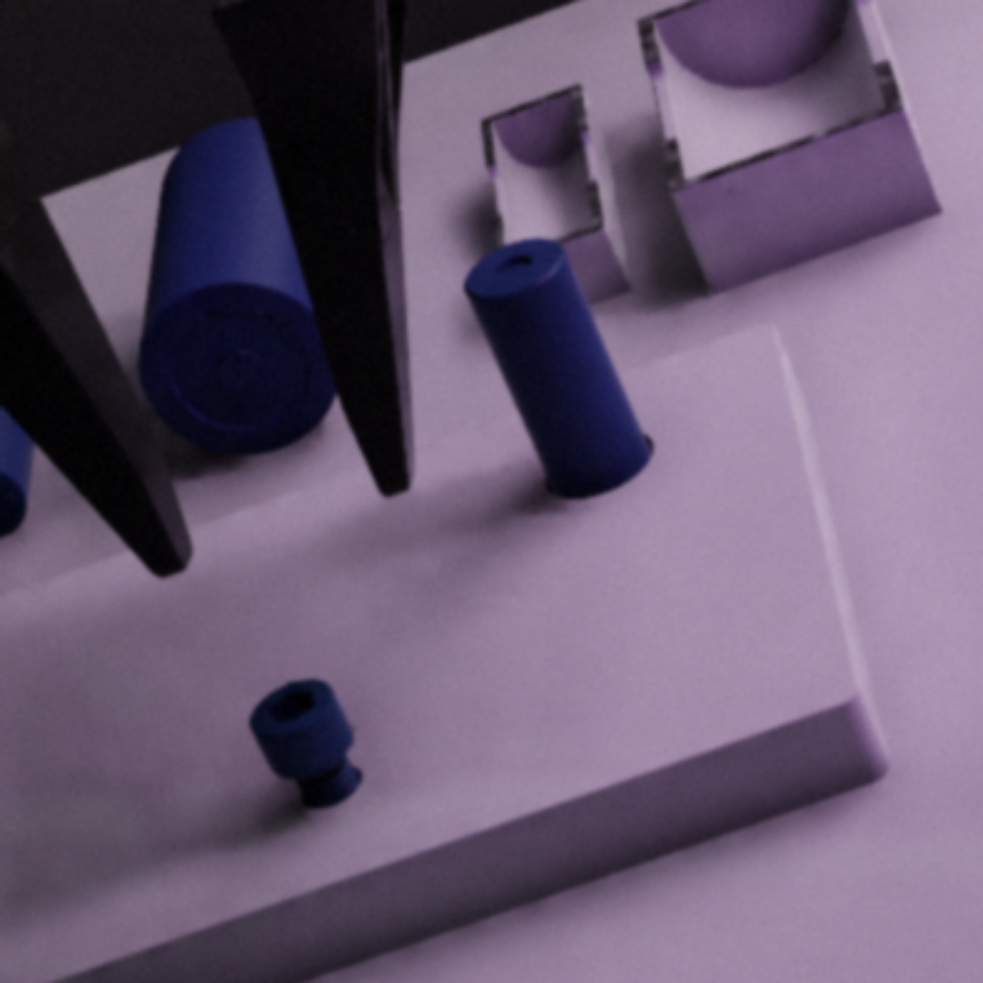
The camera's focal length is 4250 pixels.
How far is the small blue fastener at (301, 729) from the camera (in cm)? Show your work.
Actual size: about 1.7 cm
Opposite edges: (281, 689), (338, 802)
Size in the image = sqrt((338 - 281)^2 + (802 - 689)^2) = 127 px
Distance from the camera = focal length * actual size / size in the image = 4250 * 1.7 / 127 = 56.9 cm
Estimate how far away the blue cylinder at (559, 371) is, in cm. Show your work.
Actual size: about 3.9 cm
Opposite edges: (504, 247), (611, 488)
Size in the image = sqrt((611 - 504)^2 + (488 - 247)^2) = 264 px
Distance from the camera = focal length * actual size / size in the image = 4250 * 3.9 / 264 = 62.8 cm
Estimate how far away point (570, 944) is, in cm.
56.0
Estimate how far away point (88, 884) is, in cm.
58.4
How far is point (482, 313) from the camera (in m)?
0.61
